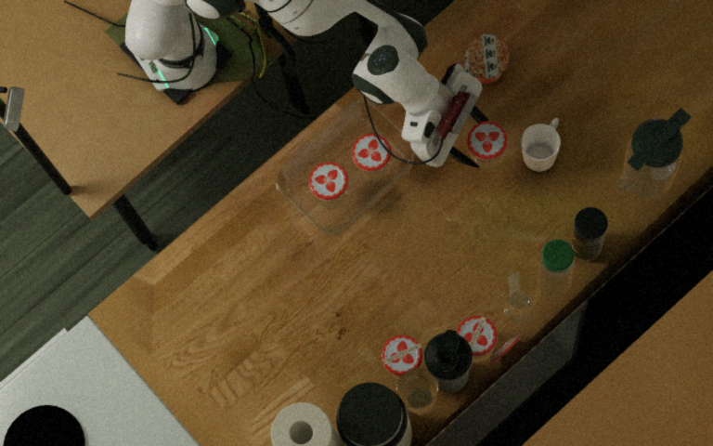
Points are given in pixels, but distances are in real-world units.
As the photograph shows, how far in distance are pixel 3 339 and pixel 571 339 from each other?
1544 mm

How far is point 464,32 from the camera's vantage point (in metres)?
3.327

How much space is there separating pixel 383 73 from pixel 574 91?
51.7 cm

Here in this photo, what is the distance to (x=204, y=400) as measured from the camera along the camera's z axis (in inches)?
122.91

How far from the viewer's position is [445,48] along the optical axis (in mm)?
3320

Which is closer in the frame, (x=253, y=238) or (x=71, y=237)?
(x=253, y=238)

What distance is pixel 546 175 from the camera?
3211 mm

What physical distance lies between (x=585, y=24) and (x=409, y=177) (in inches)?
20.19

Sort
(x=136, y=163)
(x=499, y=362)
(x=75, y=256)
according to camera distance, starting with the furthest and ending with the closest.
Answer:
(x=75, y=256)
(x=136, y=163)
(x=499, y=362)

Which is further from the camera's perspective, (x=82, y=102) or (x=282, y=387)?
(x=82, y=102)

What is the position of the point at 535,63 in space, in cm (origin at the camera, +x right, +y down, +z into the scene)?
(38.5, -34.3, 329.1)

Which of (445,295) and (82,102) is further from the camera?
(82,102)

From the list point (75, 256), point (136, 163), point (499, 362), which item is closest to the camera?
point (499, 362)

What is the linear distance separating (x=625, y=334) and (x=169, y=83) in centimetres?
138.7

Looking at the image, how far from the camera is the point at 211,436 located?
10.164 feet

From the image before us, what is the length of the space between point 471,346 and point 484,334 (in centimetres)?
3.4

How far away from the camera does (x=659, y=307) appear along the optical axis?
157.88 inches

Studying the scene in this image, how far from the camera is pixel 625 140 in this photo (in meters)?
3.219

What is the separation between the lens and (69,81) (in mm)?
3543

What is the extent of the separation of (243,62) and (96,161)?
1.331ft

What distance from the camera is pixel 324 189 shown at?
3.139 m

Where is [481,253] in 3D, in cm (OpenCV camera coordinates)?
(25.9, 6.3, 317.0)

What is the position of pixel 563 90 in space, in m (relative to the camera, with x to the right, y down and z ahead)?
(0.444, -0.283, 3.266)
